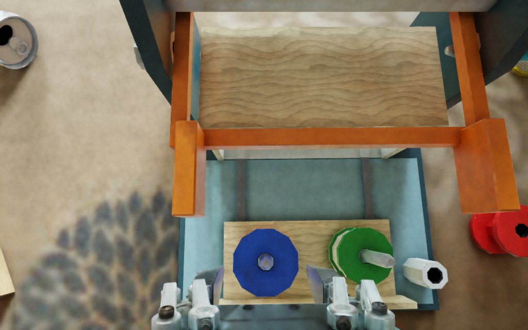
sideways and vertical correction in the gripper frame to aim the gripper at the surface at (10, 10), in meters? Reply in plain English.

The alignment correction needed for the surface at (10, 10) in the end effector's frame is 0.290 meters left and 0.258 meters up.

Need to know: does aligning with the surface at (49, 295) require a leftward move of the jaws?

Yes

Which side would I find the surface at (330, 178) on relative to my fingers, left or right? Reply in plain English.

To bring the tool in line with the surface at (330, 178), nudge it right.

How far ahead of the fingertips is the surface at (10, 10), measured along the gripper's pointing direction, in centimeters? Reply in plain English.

The axial distance from the jaws to the surface at (10, 10) is 13.1 centimeters.

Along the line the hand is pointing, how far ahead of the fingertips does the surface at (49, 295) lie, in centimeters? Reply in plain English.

The fingertips would draw level with the surface at (49, 295) after a forward move of 7.9 centimeters.

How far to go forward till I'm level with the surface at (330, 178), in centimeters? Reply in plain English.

The along-axis distance from the fingertips to the surface at (330, 178) works out to 8.8 centimeters.

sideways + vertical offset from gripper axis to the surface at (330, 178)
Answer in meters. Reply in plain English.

In gripper coordinates, pointing the fingers straight at the surface at (330, 178) calls for a shift of 0.069 meters right and 0.064 meters up.

